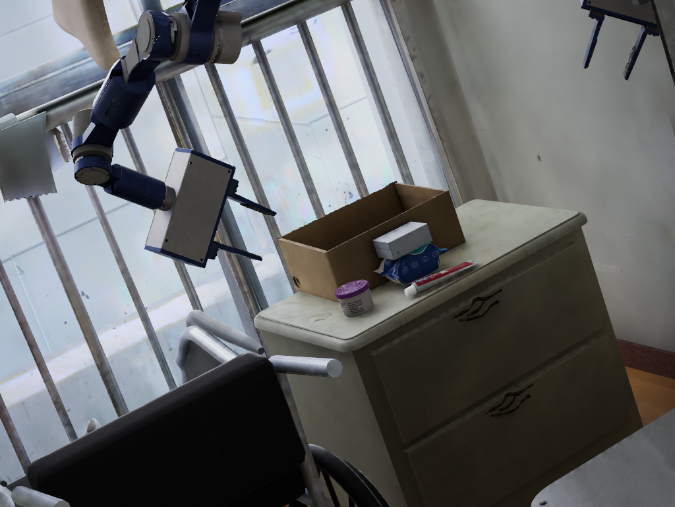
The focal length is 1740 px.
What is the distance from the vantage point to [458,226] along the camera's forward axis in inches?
127.42

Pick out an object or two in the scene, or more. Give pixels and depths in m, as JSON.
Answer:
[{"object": "purple lidded air freshener tub", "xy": [366, 303], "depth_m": 3.055}, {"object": "small carton", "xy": [401, 240], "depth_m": 3.110}]

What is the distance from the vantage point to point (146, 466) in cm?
254.0

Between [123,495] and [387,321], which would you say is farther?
[387,321]

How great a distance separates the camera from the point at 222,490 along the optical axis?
2602mm

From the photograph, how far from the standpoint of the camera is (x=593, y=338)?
3.23 meters

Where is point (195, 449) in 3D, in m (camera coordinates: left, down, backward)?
(0.210, 0.289, -2.574)

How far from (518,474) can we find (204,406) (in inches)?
31.51

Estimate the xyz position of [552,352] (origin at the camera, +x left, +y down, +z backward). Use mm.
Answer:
(-389, 179, -3167)

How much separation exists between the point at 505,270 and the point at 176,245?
0.83 meters

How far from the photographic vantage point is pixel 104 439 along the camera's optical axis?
251.9 cm

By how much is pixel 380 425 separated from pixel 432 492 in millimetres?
159

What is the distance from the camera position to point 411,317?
3.01m

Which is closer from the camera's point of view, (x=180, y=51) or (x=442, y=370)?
(x=180, y=51)

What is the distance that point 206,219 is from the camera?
8.248 ft

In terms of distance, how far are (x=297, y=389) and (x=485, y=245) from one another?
0.44m

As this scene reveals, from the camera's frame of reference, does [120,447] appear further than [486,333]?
No

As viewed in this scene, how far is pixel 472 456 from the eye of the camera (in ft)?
10.17
